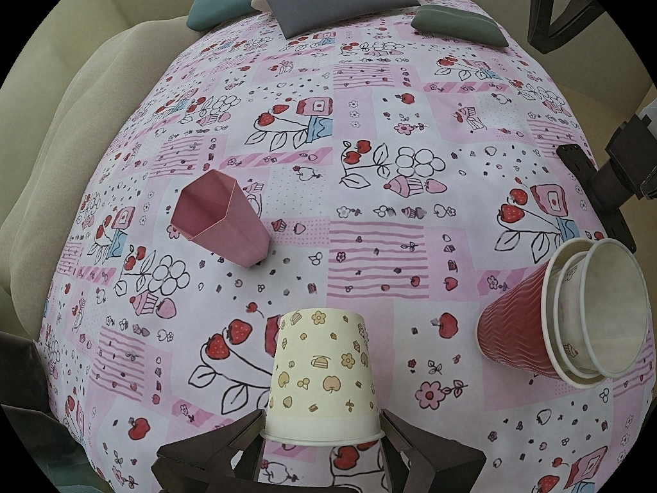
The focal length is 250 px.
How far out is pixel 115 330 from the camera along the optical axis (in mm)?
237

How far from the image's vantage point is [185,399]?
0.672 ft

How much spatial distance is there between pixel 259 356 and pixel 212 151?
0.31 metres

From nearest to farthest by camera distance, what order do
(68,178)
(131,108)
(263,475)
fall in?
(263,475), (68,178), (131,108)

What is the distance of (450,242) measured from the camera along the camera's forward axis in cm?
24.8

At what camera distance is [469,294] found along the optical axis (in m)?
0.22

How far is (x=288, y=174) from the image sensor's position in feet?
1.02

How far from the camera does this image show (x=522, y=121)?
285 mm

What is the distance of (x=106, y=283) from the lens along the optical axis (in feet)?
0.91

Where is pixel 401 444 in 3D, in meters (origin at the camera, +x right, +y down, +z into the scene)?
(0.031, 0.083, 0.079)

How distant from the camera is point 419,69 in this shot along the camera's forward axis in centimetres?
35.8

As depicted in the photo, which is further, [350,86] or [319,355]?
[350,86]

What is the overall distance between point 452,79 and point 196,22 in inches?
43.70

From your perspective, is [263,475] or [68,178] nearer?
[263,475]

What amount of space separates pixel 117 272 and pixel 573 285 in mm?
480

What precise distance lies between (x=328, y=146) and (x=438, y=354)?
285 millimetres

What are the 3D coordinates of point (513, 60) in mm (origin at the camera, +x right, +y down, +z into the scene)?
(422, -425, 347)

